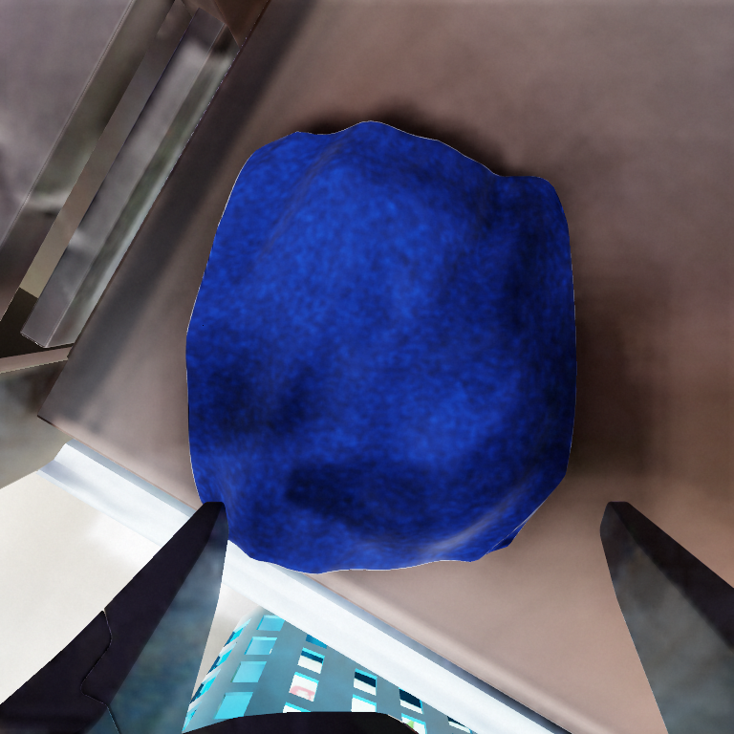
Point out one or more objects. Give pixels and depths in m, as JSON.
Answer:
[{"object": "dark blue cloth", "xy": [316, 412], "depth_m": 0.143}]

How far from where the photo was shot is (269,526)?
14.9 centimetres

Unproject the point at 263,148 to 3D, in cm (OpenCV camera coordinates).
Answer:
(-2.4, -5.1, 13.5)

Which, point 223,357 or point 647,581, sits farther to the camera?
point 223,357

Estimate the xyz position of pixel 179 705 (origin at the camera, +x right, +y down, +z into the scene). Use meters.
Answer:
(-0.035, 0.063, 0.108)

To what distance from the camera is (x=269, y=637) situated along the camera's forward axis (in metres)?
0.27

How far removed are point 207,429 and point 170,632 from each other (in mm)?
59

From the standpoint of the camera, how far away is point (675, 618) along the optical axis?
0.10m

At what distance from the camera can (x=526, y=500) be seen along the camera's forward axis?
0.14 metres

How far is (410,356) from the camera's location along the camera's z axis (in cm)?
13.7

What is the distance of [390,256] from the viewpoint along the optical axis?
134 mm

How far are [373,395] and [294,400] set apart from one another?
0.02 m

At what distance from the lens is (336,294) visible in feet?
0.45

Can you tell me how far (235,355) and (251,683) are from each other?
160mm

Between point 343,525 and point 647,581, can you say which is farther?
point 343,525

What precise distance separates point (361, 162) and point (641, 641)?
116 millimetres

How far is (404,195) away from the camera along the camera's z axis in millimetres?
127
